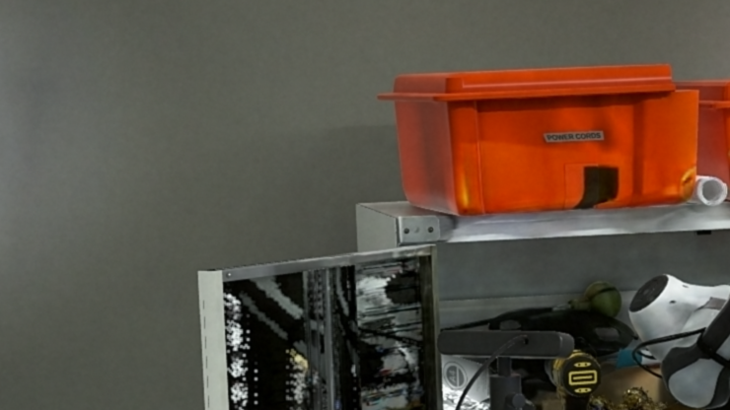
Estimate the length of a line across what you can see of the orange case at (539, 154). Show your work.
Physical span ≈ 18.8 cm
Edge pixels: (536, 69), (542, 211)
Span in pixels = √((542 - 536)² + (211 - 69)²) = 142 px
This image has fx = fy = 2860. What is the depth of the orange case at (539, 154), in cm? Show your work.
Depth = focal length · physical span / span in pixels = 2860 · 18.8 / 142 = 378.6 cm
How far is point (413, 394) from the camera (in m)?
3.780
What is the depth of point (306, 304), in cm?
360.9
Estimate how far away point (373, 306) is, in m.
3.712
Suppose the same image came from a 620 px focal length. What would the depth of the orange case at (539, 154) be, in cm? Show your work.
Depth = focal length · physical span / span in pixels = 620 · 18.8 / 142 = 82.1 cm
